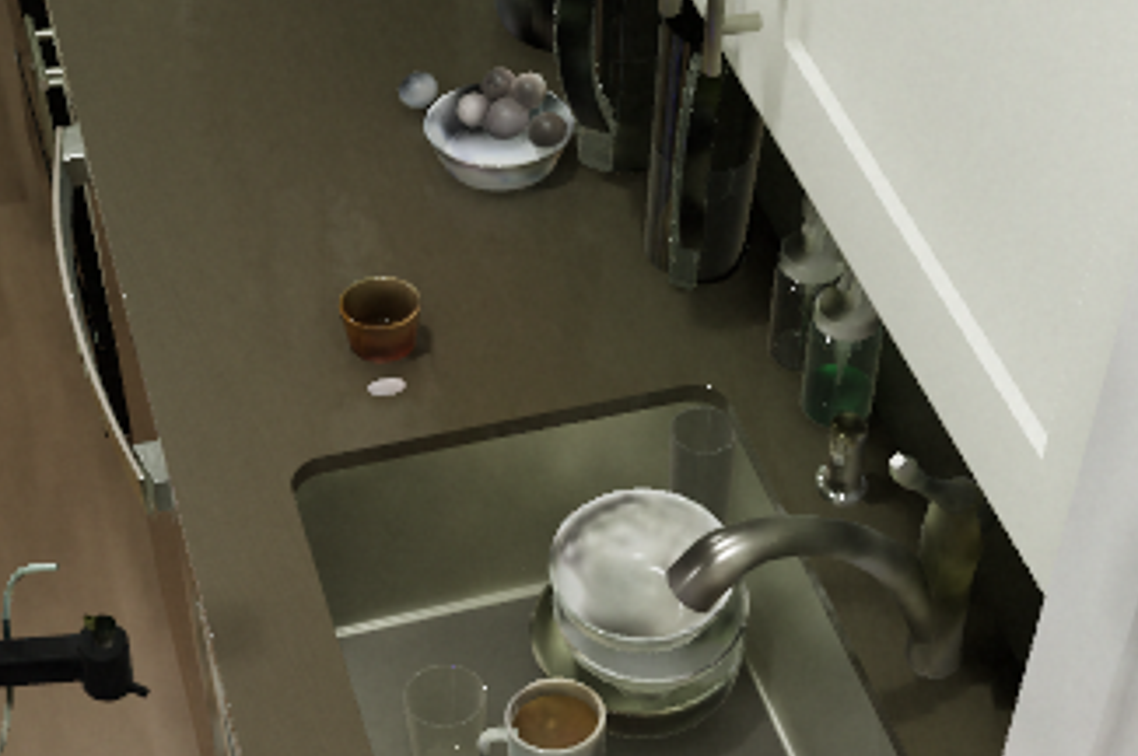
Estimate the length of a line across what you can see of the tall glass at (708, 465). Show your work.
True span ≈ 5.8 cm
Edge pixels: (668, 465), (735, 465)
Span in pixels = 735 − 668 = 67 px
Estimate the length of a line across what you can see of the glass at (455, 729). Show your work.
True span ≈ 6.1 cm
Edge pixels: (409, 729), (483, 729)
Span in pixels = 483 − 409 = 74 px
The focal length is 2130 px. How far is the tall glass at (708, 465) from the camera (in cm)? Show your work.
Depth = focal length × true span ÷ span in pixels = 2130 × 5.8 ÷ 67 = 184.4 cm
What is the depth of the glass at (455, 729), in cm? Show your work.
Depth = focal length × true span ÷ span in pixels = 2130 × 6.1 ÷ 74 = 175.6 cm
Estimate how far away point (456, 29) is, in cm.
220.4
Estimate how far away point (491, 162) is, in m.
2.057
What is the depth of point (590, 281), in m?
1.957
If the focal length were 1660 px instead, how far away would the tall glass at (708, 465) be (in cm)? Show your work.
Depth = focal length × true span ÷ span in pixels = 1660 × 5.8 ÷ 67 = 143.7 cm
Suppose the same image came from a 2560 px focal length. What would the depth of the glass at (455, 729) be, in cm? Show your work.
Depth = focal length × true span ÷ span in pixels = 2560 × 6.1 ÷ 74 = 211.0 cm
